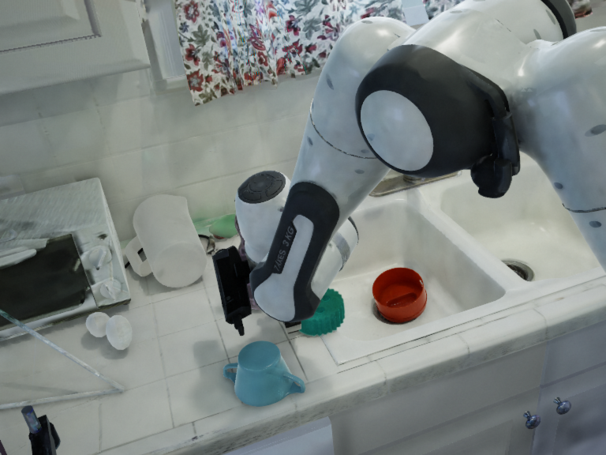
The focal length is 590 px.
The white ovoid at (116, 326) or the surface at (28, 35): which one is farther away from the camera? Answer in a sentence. Depth comparison of the white ovoid at (116, 326) and the surface at (28, 35): the farther is the white ovoid at (116, 326).
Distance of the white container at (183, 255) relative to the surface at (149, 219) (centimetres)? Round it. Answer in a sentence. The actual distance between the surface at (149, 219) and the white container at (183, 255) is close to 13 cm.
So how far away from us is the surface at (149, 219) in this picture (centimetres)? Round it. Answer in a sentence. Seen from the camera, the surface at (149, 219) lies at a depth of 125 cm.
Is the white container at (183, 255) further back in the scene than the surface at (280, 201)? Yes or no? yes
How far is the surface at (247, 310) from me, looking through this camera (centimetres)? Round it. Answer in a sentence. The surface at (247, 310) sits 89 cm from the camera.
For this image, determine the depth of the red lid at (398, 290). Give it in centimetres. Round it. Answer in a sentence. The distance between the lens and the red lid at (398, 290) is 144 cm.
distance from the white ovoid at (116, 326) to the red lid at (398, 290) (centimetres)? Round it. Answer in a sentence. distance from the white ovoid at (116, 326) to the red lid at (398, 290) is roughly 69 cm
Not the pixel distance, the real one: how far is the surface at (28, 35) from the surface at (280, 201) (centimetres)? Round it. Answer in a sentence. From the surface at (28, 35) to the surface at (280, 201) it is 44 cm.
